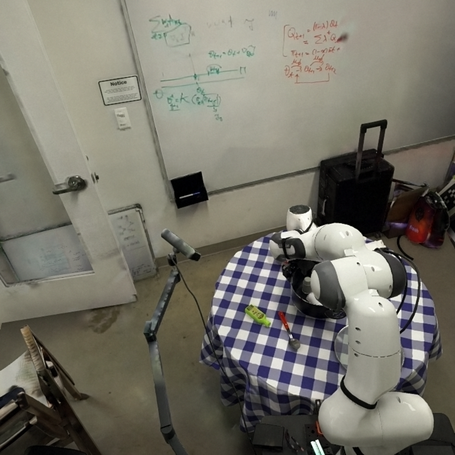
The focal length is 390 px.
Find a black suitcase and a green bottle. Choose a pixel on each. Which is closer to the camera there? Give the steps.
Black suitcase: at (361, 192), depth: about 264.6 cm
Green bottle: at (258, 316), depth: about 161.5 cm
Compare the depths: 161.5 < 264.6
Closer: green bottle
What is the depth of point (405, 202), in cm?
280.6
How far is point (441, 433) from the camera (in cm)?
123.1
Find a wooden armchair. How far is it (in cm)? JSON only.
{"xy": [15, 404], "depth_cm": 128.3}
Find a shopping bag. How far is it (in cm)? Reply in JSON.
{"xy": [427, 225], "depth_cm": 269.2}
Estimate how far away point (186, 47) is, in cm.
208.5
